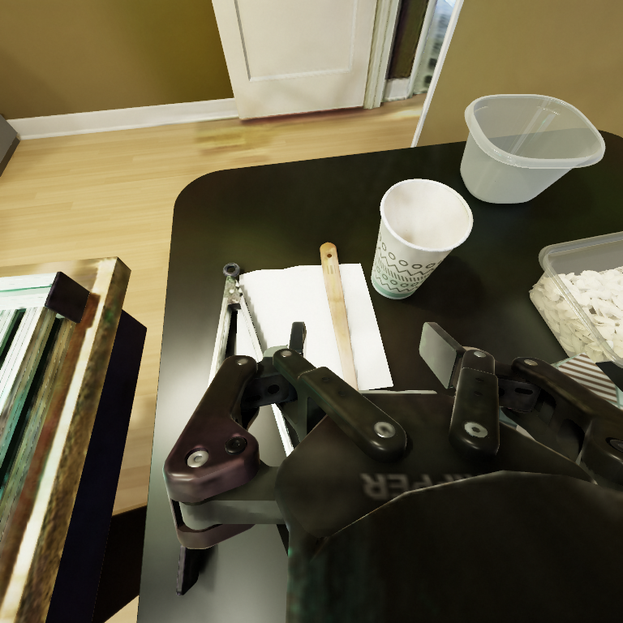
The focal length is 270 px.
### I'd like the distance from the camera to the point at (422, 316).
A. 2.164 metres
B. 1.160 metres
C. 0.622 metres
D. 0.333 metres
D

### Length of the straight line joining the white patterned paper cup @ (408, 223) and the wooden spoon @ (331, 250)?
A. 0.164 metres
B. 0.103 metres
B

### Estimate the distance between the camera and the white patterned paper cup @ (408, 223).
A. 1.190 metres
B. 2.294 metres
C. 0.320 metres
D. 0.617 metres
C

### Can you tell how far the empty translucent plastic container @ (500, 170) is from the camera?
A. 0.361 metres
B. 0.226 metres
A

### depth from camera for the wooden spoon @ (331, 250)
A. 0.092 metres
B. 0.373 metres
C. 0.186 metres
B

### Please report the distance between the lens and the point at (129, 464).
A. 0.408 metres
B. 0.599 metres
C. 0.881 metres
C

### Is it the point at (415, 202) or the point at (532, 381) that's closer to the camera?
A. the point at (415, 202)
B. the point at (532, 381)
B

